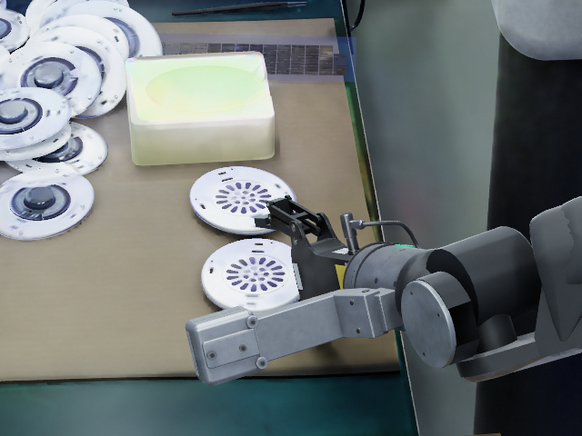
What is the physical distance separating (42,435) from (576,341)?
0.409 metres

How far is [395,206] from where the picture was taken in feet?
9.975

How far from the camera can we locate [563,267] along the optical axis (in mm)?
1344

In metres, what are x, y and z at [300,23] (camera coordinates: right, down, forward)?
(0.009, -0.182, 2.025)

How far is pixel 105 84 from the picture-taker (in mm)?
1897

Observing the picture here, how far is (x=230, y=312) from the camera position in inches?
56.46

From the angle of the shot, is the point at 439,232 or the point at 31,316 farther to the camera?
the point at 439,232

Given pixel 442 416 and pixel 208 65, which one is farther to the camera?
pixel 442 416

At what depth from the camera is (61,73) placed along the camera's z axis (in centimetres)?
187.6

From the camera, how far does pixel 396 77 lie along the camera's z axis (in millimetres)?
3331

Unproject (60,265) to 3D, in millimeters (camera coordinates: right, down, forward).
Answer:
(-181, 38, 1704)

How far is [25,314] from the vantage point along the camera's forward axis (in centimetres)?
165.1

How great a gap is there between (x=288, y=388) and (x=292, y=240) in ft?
0.359

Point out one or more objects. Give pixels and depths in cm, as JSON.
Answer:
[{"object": "dark tweezers", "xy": [238, 8], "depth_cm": 204.4}, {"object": "pale rectangular block", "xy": [172, 128], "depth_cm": 180.3}]

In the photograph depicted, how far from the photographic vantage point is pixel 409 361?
275.3cm

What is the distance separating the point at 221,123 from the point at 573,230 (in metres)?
0.524

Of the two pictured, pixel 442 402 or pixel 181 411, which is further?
pixel 442 402

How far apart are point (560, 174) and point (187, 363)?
32.9 centimetres
